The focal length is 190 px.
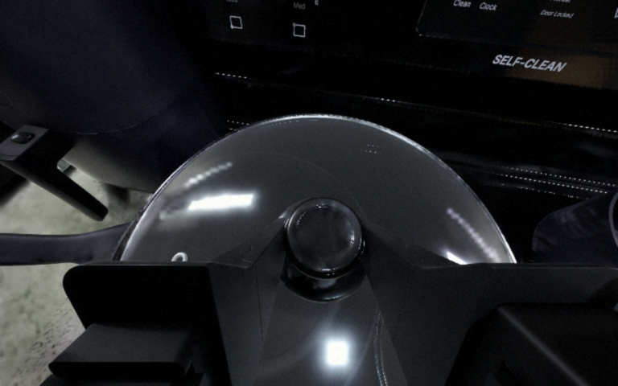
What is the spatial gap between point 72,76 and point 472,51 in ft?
1.266

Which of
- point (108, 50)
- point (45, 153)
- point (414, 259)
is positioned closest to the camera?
point (414, 259)

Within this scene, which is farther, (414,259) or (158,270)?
(414,259)

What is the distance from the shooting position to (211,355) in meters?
0.044

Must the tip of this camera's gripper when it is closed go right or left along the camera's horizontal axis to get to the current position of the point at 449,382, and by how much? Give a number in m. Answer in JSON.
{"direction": "right", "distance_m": 0.030}

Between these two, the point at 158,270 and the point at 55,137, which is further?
the point at 55,137

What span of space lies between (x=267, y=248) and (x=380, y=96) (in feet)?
0.936

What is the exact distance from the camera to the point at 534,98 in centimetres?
22.2

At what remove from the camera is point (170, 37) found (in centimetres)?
22.8

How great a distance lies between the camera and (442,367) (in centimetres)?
4.9

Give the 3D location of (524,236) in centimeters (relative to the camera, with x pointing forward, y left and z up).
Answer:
(27.4, -31.0, -6.3)

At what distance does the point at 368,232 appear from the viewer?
0.293 feet

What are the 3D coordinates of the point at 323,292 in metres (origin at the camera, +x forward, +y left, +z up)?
(0.098, -0.007, -0.051)

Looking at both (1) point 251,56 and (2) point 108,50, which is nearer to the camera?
(2) point 108,50

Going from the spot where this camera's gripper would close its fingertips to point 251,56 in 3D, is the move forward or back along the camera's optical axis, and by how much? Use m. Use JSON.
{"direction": "forward", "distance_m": 0.132}

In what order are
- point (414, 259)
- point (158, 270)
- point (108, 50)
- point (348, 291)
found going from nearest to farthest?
1. point (158, 270)
2. point (414, 259)
3. point (348, 291)
4. point (108, 50)

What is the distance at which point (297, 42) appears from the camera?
0.709 feet

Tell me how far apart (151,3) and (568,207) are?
1.804 ft

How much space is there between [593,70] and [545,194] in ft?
0.671

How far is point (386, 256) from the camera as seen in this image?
0.074m

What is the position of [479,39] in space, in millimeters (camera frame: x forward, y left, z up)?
(188, -168, 151)

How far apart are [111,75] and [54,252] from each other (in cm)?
18.4

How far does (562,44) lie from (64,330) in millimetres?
666

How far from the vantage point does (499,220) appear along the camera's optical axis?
11.46 inches

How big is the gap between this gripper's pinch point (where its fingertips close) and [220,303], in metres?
0.075

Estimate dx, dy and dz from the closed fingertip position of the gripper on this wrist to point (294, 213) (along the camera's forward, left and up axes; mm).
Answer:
(-17, 12, 9)

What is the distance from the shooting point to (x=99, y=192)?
0.358m
